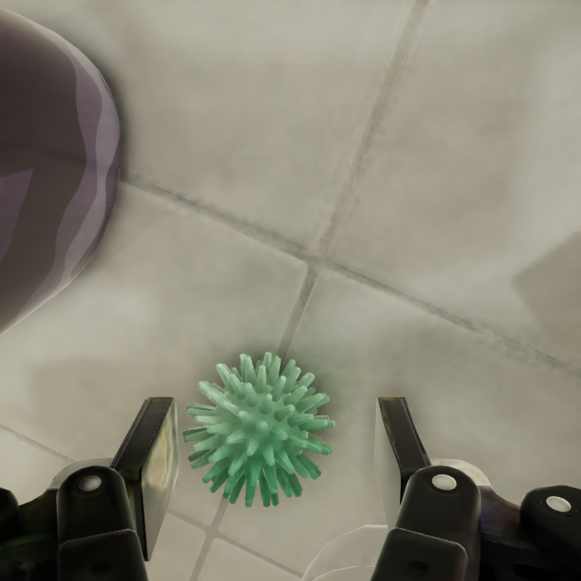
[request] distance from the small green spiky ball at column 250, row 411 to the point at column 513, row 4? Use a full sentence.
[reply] The distance separating the small green spiky ball at column 250, row 411 and the point at column 513, row 4 is roughly 10.8 centimetres.
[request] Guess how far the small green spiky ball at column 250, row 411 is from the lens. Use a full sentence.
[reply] As far as I can tell, the small green spiky ball at column 250, row 411 is 15.9 centimetres from the camera.
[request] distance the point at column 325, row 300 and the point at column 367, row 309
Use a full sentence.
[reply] The 3D distance between the point at column 325, row 300 and the point at column 367, row 309 comes to 1.1 centimetres.
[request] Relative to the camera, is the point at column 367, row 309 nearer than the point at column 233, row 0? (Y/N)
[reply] N
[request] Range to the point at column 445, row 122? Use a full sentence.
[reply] The point at column 445, row 122 sits 14.2 centimetres from the camera.
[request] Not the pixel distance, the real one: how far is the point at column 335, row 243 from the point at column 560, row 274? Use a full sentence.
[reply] Measured in 3D, the distance from the point at column 335, row 243 to the point at column 560, row 274 is 5.4 centimetres.
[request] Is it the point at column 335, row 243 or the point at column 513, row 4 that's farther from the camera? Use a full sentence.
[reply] Between the point at column 335, row 243 and the point at column 513, row 4, the more distant from the lens is the point at column 335, row 243.
